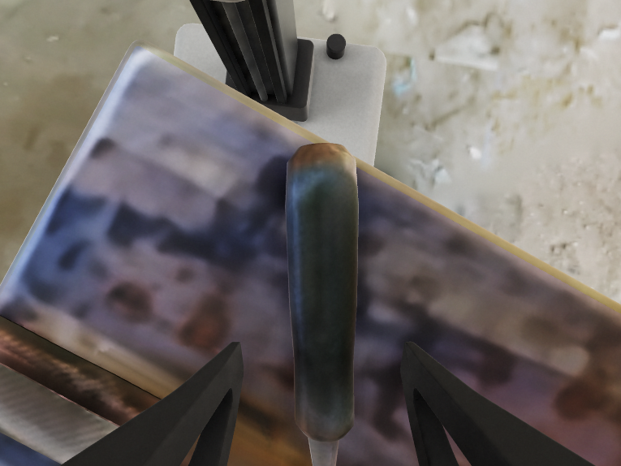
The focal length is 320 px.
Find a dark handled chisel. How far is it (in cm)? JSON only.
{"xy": [334, 261], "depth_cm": 11.3}
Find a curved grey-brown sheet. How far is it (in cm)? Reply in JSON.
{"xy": [59, 410], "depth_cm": 12.9}
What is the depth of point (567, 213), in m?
0.888
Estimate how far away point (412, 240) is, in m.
0.137
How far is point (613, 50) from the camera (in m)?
0.876
